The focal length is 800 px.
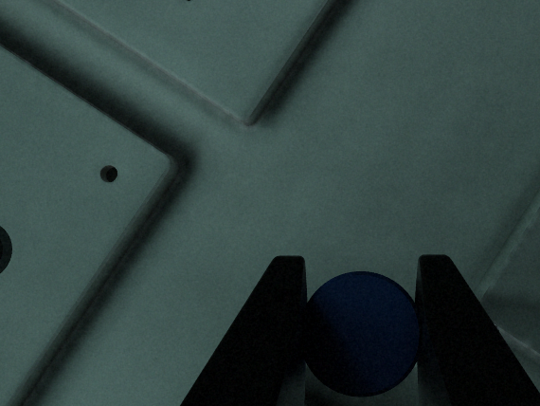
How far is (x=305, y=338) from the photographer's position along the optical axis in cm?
10.2

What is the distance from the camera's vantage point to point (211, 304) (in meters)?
0.19

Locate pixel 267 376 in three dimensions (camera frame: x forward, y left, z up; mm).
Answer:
(88, 0, -19)

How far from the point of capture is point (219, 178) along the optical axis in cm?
18.7

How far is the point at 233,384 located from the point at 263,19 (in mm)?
111

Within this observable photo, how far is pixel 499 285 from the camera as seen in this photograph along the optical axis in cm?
16.6

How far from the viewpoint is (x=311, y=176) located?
18.5cm

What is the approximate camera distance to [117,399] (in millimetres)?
187

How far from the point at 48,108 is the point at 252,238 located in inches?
2.11

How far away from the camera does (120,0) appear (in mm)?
183

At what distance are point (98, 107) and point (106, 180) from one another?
0.02 meters

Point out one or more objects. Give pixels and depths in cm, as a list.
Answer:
- blue peg (342, 316): 10.1 cm

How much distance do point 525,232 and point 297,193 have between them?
52 millimetres

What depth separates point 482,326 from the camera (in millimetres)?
92

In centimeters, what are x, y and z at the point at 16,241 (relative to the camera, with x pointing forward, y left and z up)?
(18.2, 5.5, -0.8)
